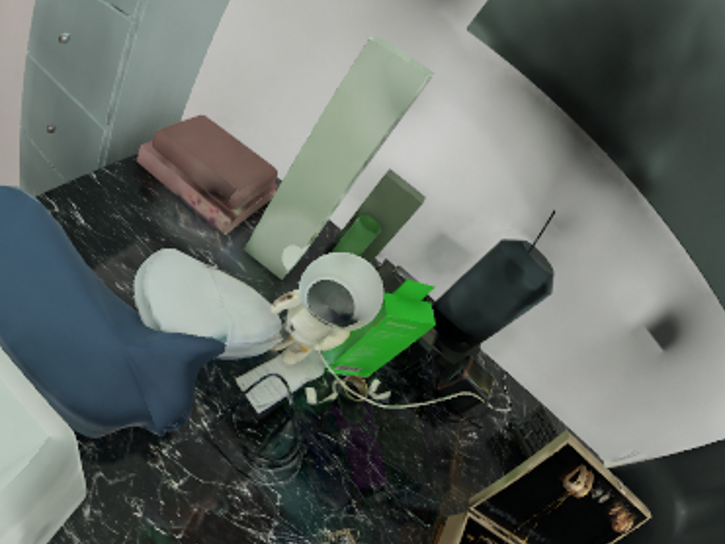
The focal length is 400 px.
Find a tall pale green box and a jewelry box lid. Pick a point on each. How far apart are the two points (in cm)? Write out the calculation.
Tall pale green box: pixel (372, 87), depth ≈ 43.2 cm
Jewelry box lid: pixel (567, 529), depth ≈ 43.6 cm
Difference in the image plane ≈ 70.2 cm
Depth difference = 43.6 - 43.2 = 0.4 cm
Distance = sqrt(difference in the image plane^2 + depth difference^2) = sqrt(70.2^2 + 0.4^2) = 70.2 cm
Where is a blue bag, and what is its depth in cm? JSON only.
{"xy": [122, 372], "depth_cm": 31.5}
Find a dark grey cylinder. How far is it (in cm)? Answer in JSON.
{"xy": [497, 288], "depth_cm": 60.7}
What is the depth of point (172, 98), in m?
0.775
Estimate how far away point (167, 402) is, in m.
0.344
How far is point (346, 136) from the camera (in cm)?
47.6
